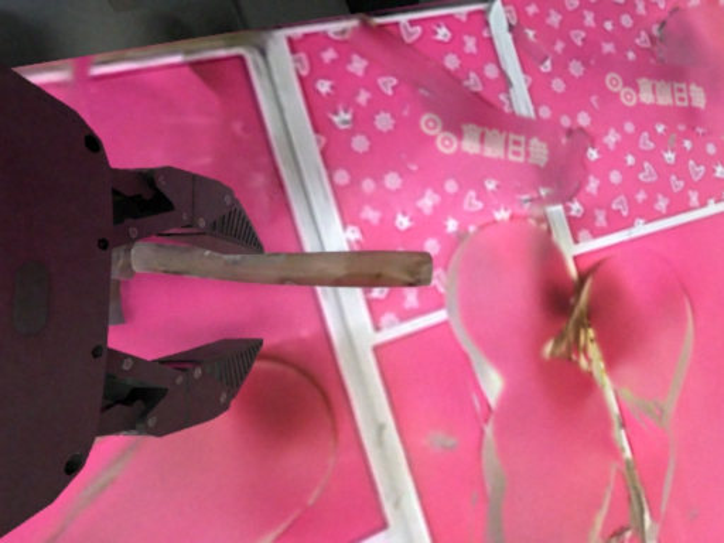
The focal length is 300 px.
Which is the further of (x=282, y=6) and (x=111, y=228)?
(x=282, y=6)

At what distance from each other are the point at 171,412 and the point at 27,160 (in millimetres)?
93

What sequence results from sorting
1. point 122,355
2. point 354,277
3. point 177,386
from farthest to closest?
point 354,277 → point 177,386 → point 122,355

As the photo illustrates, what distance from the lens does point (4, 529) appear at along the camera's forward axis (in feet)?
0.165

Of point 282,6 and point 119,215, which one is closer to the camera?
point 119,215

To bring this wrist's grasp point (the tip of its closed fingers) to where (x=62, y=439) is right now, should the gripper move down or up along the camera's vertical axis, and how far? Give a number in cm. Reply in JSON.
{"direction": "down", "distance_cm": 1.7}

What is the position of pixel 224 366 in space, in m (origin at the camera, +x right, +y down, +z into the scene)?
(-0.069, 0.048, 0.150)

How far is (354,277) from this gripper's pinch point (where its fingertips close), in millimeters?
82

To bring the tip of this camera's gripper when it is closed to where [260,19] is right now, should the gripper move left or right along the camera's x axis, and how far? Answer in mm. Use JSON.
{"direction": "left", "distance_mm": 117}

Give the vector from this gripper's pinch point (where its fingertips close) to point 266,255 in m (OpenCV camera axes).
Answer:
(0.004, -0.029, 0.031)

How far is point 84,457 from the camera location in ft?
0.209

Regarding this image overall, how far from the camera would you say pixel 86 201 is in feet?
0.215

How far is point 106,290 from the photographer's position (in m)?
0.070

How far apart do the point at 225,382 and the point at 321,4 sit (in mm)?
745

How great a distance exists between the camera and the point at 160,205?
116mm

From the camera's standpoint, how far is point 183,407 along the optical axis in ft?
0.387

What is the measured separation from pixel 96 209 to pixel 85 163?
1.0 centimetres

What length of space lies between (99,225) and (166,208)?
0.171 ft

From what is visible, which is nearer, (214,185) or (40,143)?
(40,143)

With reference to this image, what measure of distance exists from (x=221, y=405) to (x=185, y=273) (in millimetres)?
115

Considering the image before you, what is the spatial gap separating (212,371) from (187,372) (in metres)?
0.018

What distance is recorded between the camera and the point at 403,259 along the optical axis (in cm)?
24.8

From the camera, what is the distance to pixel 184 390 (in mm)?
119

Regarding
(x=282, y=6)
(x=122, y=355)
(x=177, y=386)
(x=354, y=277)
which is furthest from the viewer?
(x=282, y=6)

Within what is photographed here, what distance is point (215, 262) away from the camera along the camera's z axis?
0.726ft

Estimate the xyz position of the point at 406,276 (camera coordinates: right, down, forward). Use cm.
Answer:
(3.7, 0.4, 24.7)

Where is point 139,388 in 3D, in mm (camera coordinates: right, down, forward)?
(-83, 43, 112)
